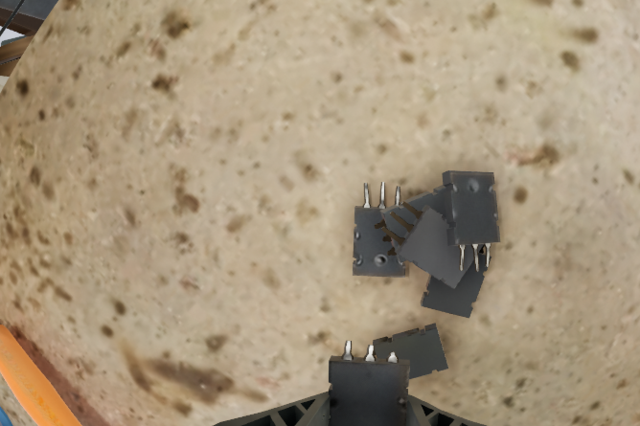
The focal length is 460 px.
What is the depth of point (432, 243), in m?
0.155
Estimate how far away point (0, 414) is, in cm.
18.8
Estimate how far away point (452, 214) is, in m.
0.152
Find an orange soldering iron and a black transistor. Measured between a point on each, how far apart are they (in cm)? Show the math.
Orange soldering iron: pixel (40, 398), depth ≈ 16.2 cm
Black transistor: pixel (471, 229), depth ≈ 15.4 cm
Offset in the image plane ≈ 21.0 cm
Depth offset = 16.2 - 15.4 = 0.8 cm
Distance = sqrt(offset in the image plane^2 + depth offset^2) = sqrt(21.0^2 + 0.8^2) = 21.0 cm
